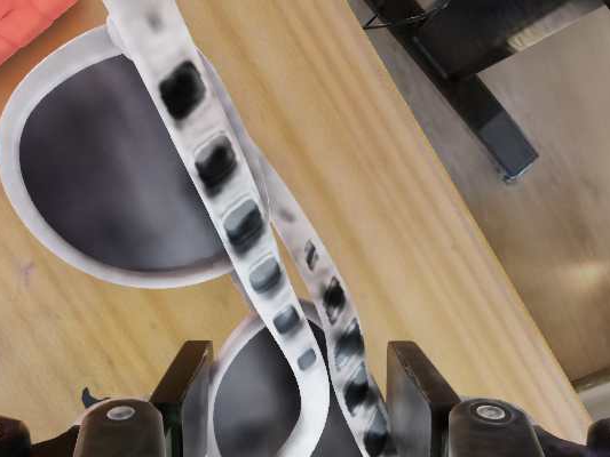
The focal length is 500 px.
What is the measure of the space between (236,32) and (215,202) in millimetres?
125

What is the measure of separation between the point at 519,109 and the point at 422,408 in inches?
46.32

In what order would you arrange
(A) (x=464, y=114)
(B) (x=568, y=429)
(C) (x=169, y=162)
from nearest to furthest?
(C) (x=169, y=162), (B) (x=568, y=429), (A) (x=464, y=114)

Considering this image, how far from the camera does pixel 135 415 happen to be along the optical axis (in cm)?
7.4

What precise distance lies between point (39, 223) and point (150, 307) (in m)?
0.116

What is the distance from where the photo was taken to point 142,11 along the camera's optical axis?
7.1 centimetres

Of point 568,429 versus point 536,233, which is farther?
point 536,233

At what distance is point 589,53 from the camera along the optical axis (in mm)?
1126

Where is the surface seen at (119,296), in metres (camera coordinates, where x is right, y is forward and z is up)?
(-0.074, 0.194, -0.027)

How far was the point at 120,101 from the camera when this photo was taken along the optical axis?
0.084 meters

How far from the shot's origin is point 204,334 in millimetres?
197

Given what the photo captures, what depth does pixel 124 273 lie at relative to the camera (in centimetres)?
9.6

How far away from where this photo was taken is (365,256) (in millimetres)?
197

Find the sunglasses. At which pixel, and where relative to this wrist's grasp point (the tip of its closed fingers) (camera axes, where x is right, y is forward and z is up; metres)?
[157,163], offset (-0.026, -0.032, 0.049)

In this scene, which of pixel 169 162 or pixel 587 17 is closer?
pixel 169 162

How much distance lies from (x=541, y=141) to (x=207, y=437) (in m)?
1.195

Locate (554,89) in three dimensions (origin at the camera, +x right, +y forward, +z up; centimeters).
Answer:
(55.6, 113.0, 31.1)

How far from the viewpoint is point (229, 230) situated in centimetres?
8.6
